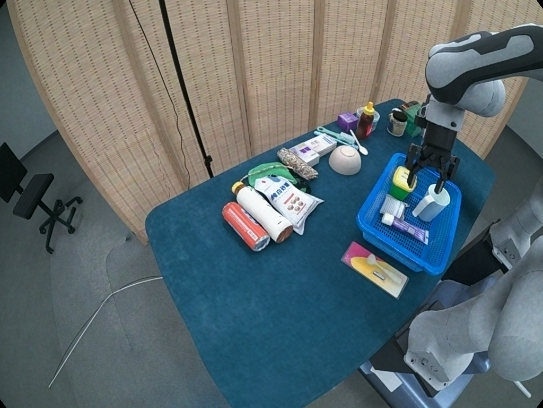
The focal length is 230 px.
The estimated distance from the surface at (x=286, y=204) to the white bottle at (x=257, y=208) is 9 centimetres.
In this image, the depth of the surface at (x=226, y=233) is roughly 64 centimetres.
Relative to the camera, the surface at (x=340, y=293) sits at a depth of 53 centimetres.
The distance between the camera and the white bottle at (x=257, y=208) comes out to 62 centimetres.
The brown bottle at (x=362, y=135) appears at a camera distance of 84 centimetres.
